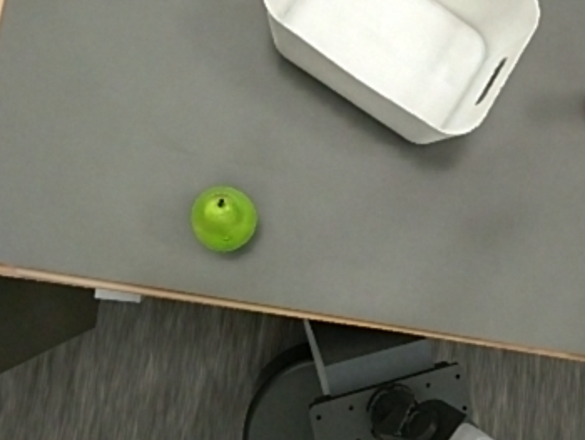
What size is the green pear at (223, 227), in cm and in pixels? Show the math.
Physical span ≈ 6.9 cm
Endpoints: (223, 187), (223, 250)
Span in pixels = 250 - 187 = 63 px
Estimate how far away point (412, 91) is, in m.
0.466
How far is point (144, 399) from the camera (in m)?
1.123
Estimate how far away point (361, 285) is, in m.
0.443
